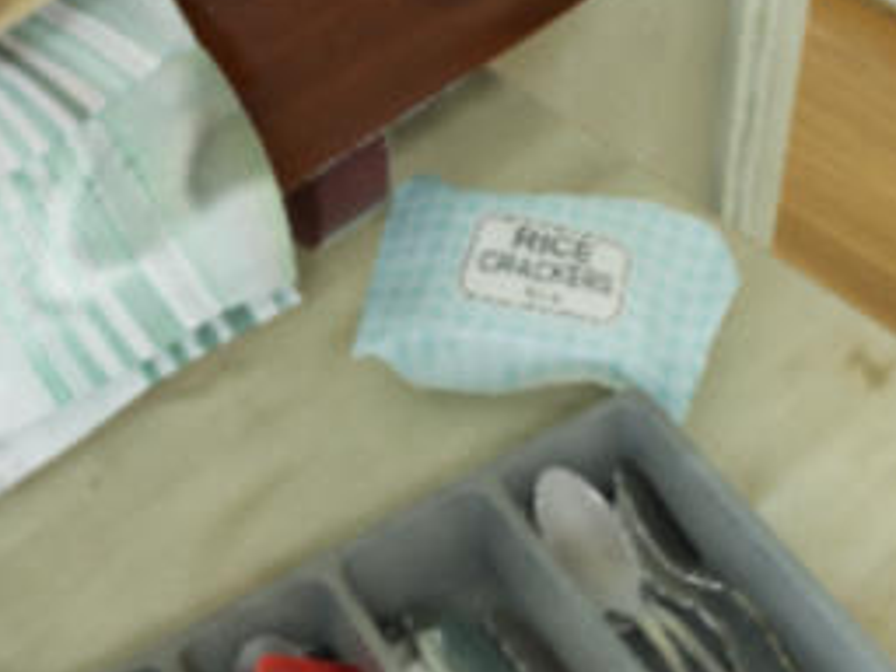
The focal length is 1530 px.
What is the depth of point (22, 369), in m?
0.460
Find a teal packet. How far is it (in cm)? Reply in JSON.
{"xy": [621, 285], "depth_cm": 58.6}
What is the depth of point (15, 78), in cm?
50.4
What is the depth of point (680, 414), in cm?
57.2
